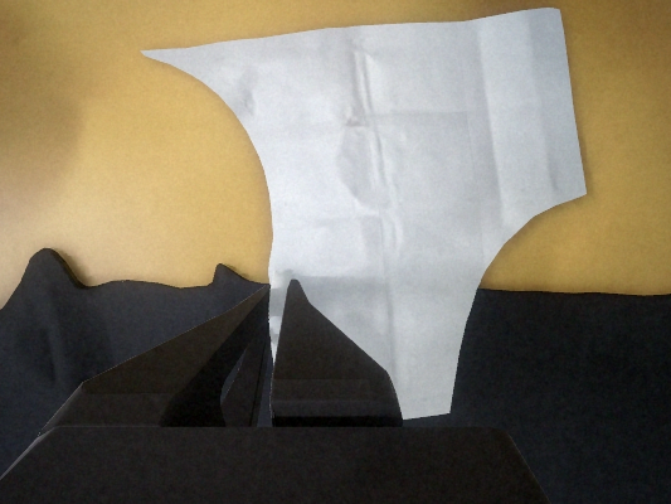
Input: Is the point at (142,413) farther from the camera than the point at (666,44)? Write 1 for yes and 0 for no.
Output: 0
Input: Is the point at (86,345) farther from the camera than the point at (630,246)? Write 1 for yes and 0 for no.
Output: 0
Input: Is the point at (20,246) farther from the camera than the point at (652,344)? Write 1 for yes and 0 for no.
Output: 0
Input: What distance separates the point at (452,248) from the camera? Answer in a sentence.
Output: The depth is 132 millimetres.
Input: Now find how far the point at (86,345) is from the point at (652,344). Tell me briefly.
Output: Roughly 293 millimetres in a straight line.
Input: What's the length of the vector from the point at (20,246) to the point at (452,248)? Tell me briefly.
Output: About 221 millimetres.
